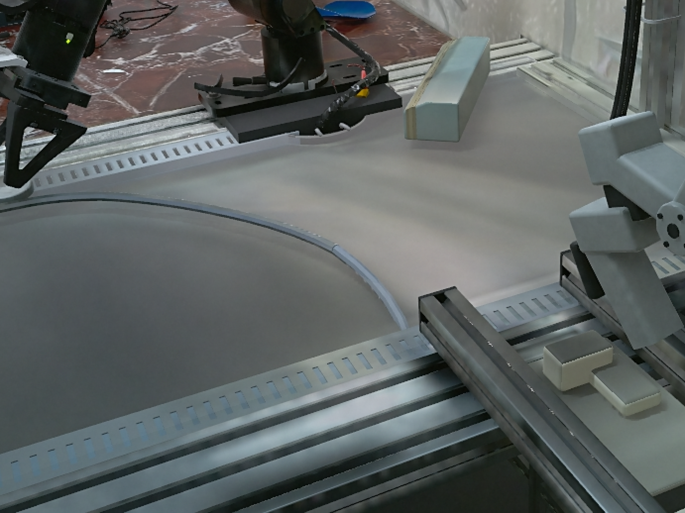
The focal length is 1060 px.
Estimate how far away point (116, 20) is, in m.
1.410
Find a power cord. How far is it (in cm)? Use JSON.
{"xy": [119, 30], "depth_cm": 135.8}
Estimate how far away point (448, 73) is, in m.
1.101
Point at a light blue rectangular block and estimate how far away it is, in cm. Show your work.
Location: (463, 70)
Edges: (423, 77), (476, 101)
Size in the image = √((476 - 423)² + (101 - 77)²) = 58 px
Real size ≈ 6.2 cm
Depth = focal length · real size / size in the image = 1060 · 6.2 / 58 = 113.3 cm
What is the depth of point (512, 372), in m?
0.680
